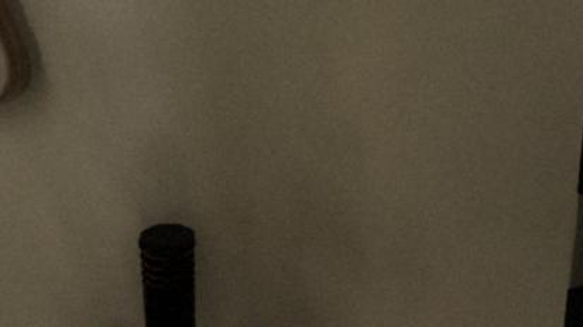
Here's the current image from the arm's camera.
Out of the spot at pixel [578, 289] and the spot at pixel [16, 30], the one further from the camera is the spot at pixel [578, 289].
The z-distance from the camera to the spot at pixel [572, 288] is 17.9cm.
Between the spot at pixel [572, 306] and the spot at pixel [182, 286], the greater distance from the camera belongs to the spot at pixel [572, 306].
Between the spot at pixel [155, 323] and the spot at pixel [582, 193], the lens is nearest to the spot at pixel [155, 323].
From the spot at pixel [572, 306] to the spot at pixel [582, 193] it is 5.0cm.
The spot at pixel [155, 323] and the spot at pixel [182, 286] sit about 1.7cm from each other.
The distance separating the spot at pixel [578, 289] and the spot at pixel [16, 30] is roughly 22.2cm.
